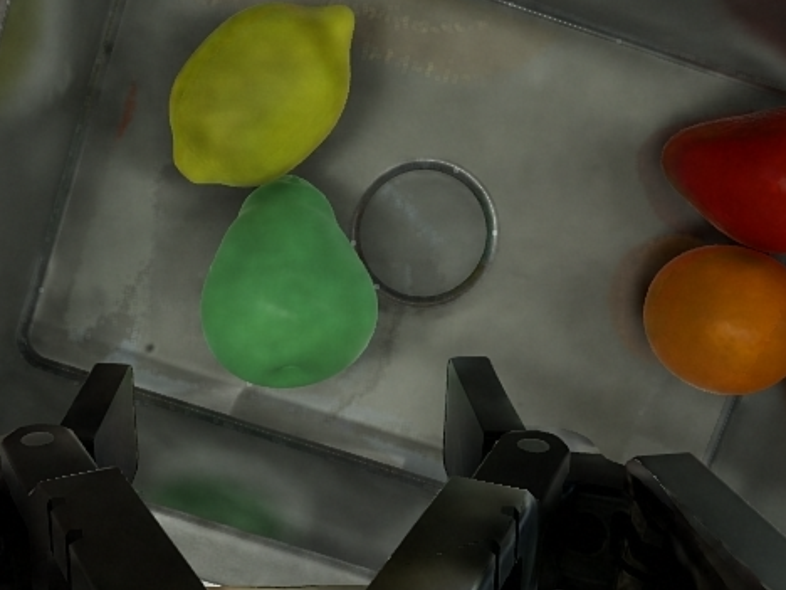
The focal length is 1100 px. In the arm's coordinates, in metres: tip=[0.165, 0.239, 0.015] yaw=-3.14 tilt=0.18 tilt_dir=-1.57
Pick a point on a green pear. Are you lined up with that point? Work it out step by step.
Green pear: at (276, 256)
Where the gripper would land: (293, 350)
Gap right in the image ≈ -0.005 m
Gap up in the image ≈ 0.024 m
Image right, in the arm's axes = (cos(yaw), sin(yaw)) = (cos(-3.14), sin(-3.14)) = (-1.000, -0.002)
Image up, in the arm's axes = (-sin(yaw), cos(yaw)) = (0.002, -1.000)
Move = gap right · image right + gap up · image up = -0.005 · (-1.000, -0.002) + 0.024 · (0.002, -1.000) = (0.005, -0.024) m
Goal = tip + move = (0.165, 0.239) + (0.005, -0.024) = (0.170, 0.215) m
Length of the move = √(0.005² + (-0.024)²) = 0.025 m
Lined up (within 0.02 m)? 0.025 ≥ 0.02, so no
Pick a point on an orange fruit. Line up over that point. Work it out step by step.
Orange fruit: at (756, 338)
Where the gripper would land: (293, 350)
Gap right in the image ≈ 0.119 m
Gap up in the image ≈ 0.003 m
Image right, in the arm's axes = (cos(yaw), sin(yaw)) = (cos(-3.14), sin(-3.14)) = (-1.000, -0.002)
Image up, in the arm's axes = (-sin(yaw), cos(yaw)) = (0.002, -1.000)
Move = gap right · image right + gap up · image up = 0.119 · (-1.000, -0.002) + 0.003 · (0.002, -1.000) = (-0.119, -0.003) m
Goal = tip + move = (0.165, 0.239) + (-0.119, -0.003) = (0.046, 0.236) m
Length of the move = √((-0.119)² + (-0.003)²) = 0.119 m
Lined up already (within 0.02 m)? 0.119 ≥ 0.02, so no
